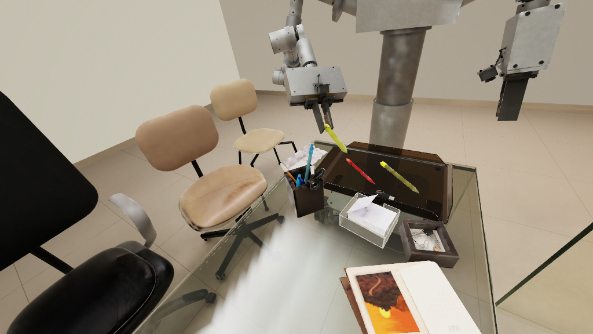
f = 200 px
the tan chair at column 191, row 135 range from camera: 1044 millimetres.
extra camera distance pixel column 490, row 242 compared to the clear note holder at column 376, row 236: 732 millimetres.
the tan chair at column 191, row 135 → pixel column 384, row 211 length: 990 millimetres.
excess range of pixel column 362, row 210 relative to the dark paper clip box at column 407, row 228: 66 millimetres.
nearest to cam (pixel column 520, row 254|pixel column 384, row 211): Pixel column 384, row 211.
